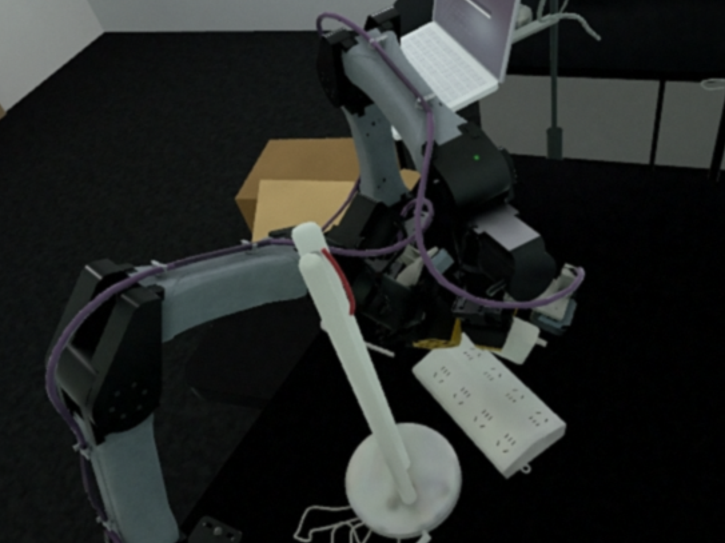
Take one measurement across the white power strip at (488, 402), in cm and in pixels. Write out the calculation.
Actual size ≈ 10.6 cm
Endpoints: (462, 429), (515, 376)
Size in the image = √((515 − 462)² + (429 − 376)²) = 75 px
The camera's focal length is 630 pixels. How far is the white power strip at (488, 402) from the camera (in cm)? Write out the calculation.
Depth = focal length × actual size ÷ size in the image = 630 × 10.6 ÷ 75 = 89.0 cm
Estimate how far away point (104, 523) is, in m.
0.63
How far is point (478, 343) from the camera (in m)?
0.77
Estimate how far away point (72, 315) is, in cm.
54.9
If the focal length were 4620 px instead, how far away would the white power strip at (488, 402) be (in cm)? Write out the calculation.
Depth = focal length × actual size ÷ size in the image = 4620 × 10.6 ÷ 75 = 653.0 cm
